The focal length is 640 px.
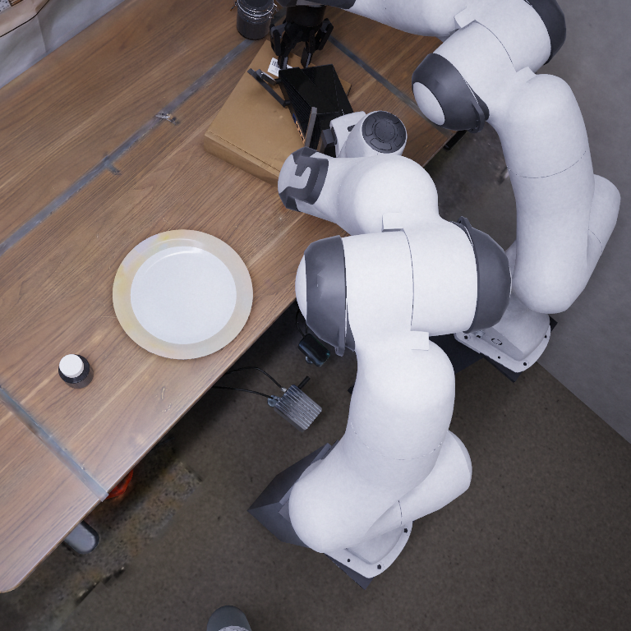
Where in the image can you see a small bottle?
[83, 382]

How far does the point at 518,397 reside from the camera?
7.341 ft

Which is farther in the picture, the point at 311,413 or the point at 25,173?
the point at 311,413

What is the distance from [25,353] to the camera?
1.158 m

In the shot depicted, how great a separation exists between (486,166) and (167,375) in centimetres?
107.9

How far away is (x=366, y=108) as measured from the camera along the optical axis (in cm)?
144.6

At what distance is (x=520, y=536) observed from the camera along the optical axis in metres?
2.091

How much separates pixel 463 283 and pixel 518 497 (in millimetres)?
1726

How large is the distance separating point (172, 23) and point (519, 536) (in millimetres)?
1810

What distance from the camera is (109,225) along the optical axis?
49.57 inches

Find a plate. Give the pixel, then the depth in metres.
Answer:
(167,299), 1.231 metres

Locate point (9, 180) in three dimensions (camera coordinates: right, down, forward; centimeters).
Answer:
(-59.8, -26.4, 125.3)

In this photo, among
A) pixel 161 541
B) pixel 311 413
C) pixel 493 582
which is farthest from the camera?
pixel 493 582

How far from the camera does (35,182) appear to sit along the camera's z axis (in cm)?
126.0

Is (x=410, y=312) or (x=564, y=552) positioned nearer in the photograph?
(x=410, y=312)

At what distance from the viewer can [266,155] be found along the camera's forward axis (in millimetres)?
1302

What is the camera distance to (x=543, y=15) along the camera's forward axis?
818 mm

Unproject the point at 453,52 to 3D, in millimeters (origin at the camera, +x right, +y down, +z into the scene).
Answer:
(178, -338, 823)

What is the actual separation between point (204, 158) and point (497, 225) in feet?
3.163
